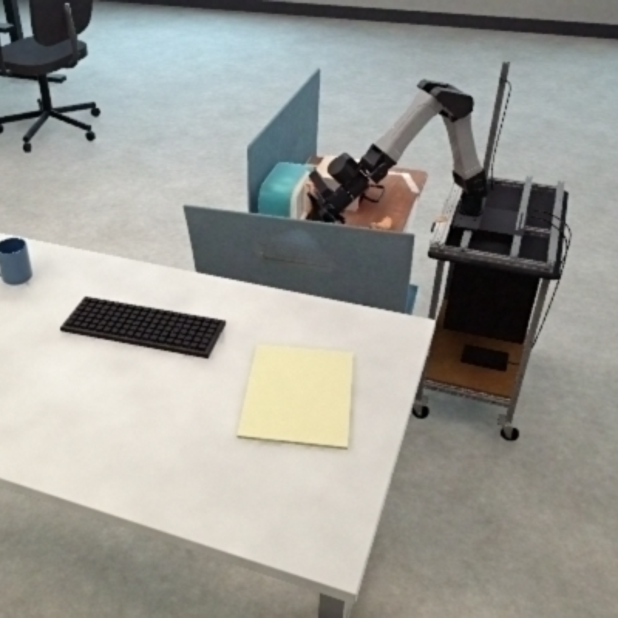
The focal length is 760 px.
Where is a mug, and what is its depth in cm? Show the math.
Pixel: (13, 274)
Opposite edges: (8, 237), (8, 283)
Size in the image = 283 − 237 = 46 px
True size ≈ 11.8 cm
Distance from the camera = focal length × true size ÷ size in the image = 760 × 11.8 ÷ 46 = 195.0 cm
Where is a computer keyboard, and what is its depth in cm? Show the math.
Pixel: (176, 329)
Opposite edges: (71, 314), (217, 339)
Size in the image = √((217 − 71)² + (339 − 314)²) = 148 px
True size ≈ 35.4 cm
Distance from the camera = focal length × true size ÷ size in the image = 760 × 35.4 ÷ 148 = 181.8 cm
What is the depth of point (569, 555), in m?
2.043
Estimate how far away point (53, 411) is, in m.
1.529
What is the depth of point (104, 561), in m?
2.081
